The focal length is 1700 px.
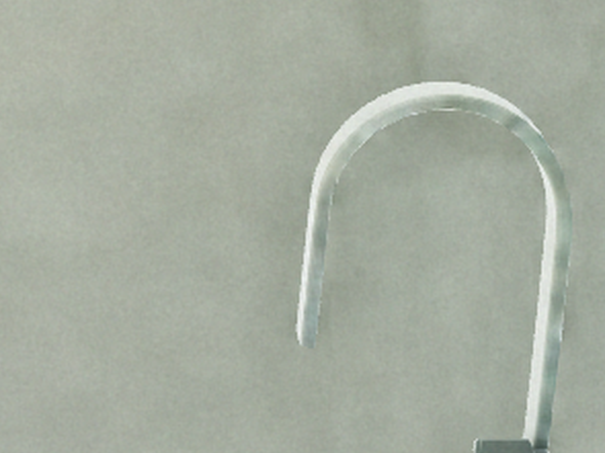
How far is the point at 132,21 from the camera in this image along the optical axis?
0.663ft

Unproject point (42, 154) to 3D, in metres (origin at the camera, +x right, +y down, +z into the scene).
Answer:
(-0.031, -0.009, 0.206)

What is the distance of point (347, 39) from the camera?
0.202 metres

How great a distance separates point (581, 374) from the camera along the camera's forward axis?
8.32 inches

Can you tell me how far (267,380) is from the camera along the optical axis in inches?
8.37

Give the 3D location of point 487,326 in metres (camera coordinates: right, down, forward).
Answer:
(0.023, 0.012, 0.210)

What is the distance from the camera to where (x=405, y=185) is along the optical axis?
206mm

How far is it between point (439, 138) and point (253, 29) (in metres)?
0.026

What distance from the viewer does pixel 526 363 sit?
0.211 m

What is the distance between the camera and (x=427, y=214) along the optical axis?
20.7cm

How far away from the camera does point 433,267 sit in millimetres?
208

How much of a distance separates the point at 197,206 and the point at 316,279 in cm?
5.0

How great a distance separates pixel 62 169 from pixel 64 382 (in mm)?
27
